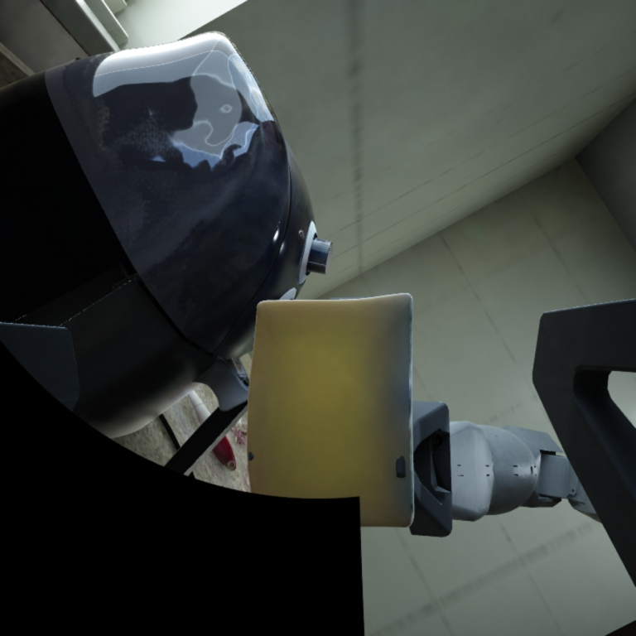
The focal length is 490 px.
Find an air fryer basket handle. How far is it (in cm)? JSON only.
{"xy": [228, 381], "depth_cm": 43.5}
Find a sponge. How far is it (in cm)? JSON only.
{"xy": [320, 362], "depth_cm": 20.7}
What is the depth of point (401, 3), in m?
0.717
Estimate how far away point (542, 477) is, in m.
0.682
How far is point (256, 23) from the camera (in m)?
0.613
